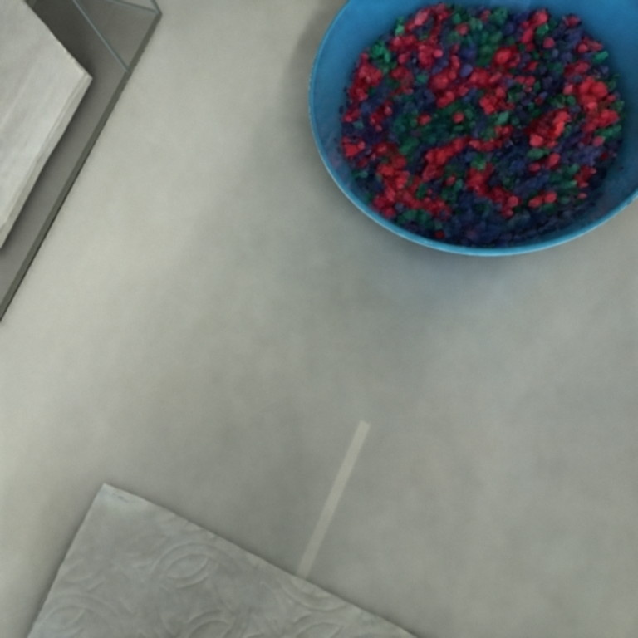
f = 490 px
Guess how far the spot at pixel [72, 334] is from the lens. Roughly is fine. Say it as you would aloud.
Answer: thirty-one centimetres
Camera-to-spot at pixel [439, 600] range? Roughly is fine. Say it as you would aloud.
Answer: twenty-five centimetres
i need the depth for the spot at pixel [269, 509]
Roughly is fine. Say it as you would aloud.
Answer: twenty-seven centimetres
the spot at pixel [557, 414] further than 50 centimetres from cam
Answer: no
Does the gap between the lens and the spot at pixel [85, 571] exceed 63 centimetres?
Answer: no
The spot at pixel [348, 165] — depth? Roughly is fine. Say it as you would aloud.
Answer: twenty-seven centimetres
What's the depth of the spot at pixel [420, 325] in this frame? Roughly is fine. Say it as you would aloud.
Answer: twenty-eight centimetres
